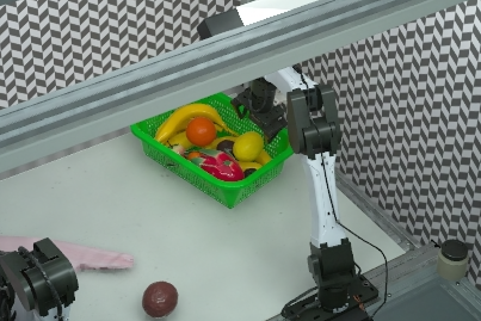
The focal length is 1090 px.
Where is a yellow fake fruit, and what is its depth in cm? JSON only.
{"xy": [242, 148], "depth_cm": 258.5}
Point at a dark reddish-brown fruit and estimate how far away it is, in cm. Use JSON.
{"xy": [156, 306], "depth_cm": 223.2}
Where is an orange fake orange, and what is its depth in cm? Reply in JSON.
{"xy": [203, 134], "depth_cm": 262.5}
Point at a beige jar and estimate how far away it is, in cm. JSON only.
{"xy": [450, 267], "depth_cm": 232.8}
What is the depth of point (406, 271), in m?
2.385
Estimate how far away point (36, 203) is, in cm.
256.9
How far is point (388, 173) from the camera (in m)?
2.529
